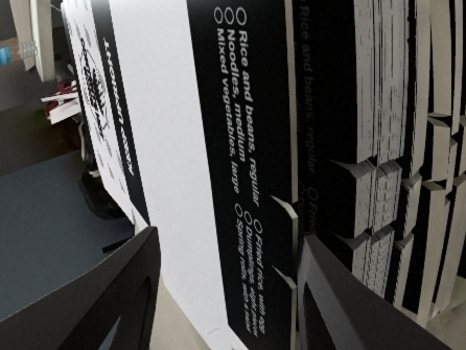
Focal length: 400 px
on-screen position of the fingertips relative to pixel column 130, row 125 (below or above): below
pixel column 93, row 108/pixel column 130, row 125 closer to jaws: pixel column 130, row 125
